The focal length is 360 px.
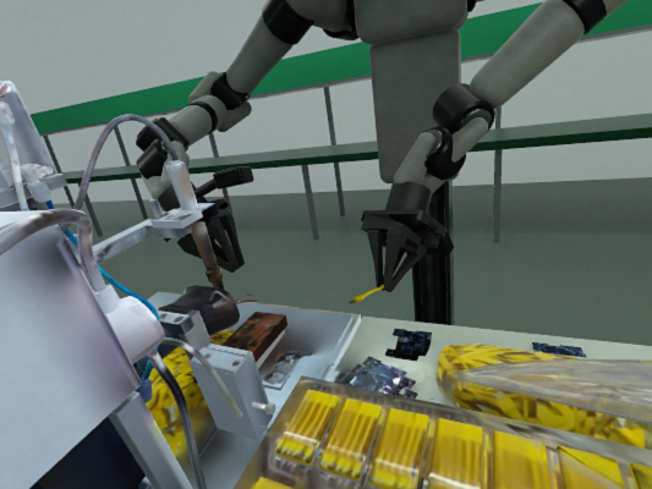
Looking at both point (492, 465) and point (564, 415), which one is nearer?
point (492, 465)

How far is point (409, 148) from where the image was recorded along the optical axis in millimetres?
751

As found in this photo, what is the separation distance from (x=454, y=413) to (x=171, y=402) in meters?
0.30

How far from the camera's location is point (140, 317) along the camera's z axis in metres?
0.22

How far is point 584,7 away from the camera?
39.1 centimetres

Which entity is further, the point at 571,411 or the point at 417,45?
the point at 417,45

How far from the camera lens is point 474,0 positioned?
62.4 cm

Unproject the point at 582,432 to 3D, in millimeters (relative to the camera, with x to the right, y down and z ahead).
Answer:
(180, 132, 253)

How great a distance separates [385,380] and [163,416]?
0.796 ft

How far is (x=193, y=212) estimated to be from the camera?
14.31 inches

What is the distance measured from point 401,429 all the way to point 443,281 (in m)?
0.75

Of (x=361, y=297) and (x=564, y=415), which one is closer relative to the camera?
(x=564, y=415)

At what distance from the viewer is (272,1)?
0.66 m

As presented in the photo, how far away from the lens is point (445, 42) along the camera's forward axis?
2.151 feet

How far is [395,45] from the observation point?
689mm

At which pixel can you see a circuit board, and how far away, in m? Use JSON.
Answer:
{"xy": [377, 364], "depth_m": 0.415}

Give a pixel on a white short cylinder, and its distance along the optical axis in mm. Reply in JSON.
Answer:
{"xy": [124, 313], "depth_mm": 217}

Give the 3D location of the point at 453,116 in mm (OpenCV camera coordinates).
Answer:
(162, -162, 460)
